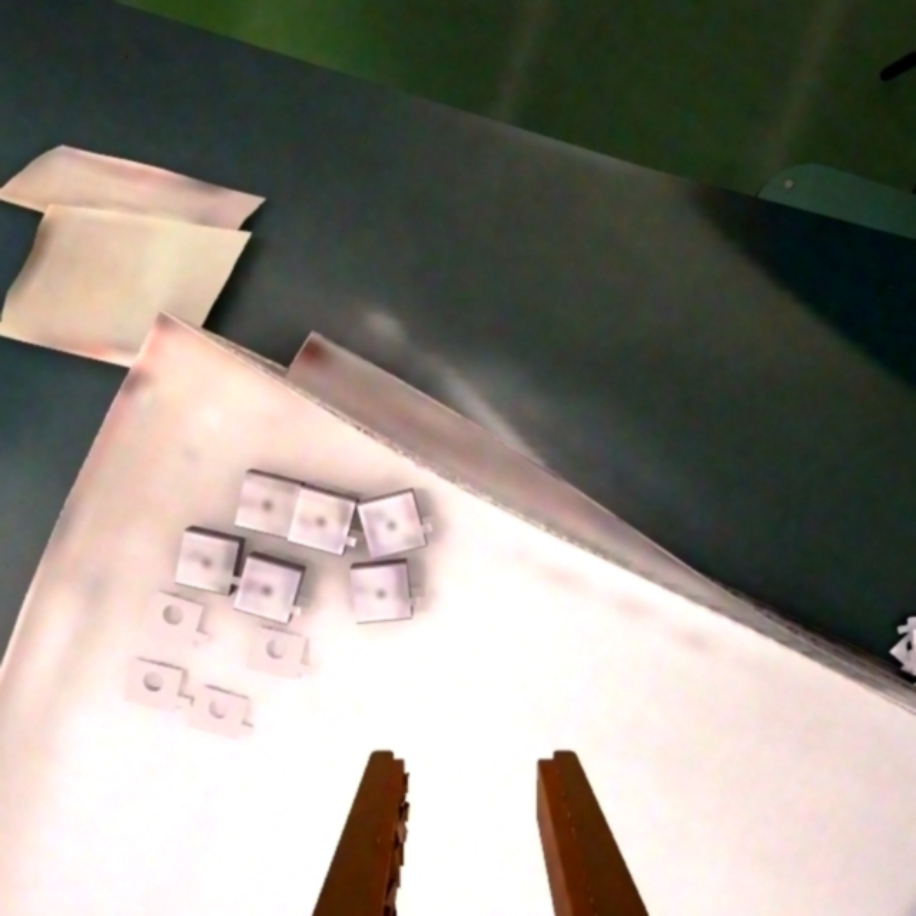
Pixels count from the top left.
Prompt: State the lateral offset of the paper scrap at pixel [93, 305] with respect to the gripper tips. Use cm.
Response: left: 14.8

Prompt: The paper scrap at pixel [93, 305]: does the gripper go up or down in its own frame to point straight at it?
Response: up

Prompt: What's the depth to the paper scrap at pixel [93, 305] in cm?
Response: 20.2

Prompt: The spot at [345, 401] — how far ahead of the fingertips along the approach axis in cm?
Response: 7.6

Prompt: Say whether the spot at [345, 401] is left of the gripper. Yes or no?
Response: Yes.

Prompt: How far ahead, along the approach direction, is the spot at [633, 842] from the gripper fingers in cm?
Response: 6.0

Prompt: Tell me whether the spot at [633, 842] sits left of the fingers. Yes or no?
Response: No.

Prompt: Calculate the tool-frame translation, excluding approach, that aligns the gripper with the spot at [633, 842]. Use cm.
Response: right: 5.3 / down: 6.9

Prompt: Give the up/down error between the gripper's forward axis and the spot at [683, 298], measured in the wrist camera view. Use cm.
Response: up: 11.1

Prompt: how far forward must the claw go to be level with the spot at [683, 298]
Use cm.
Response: 11.4

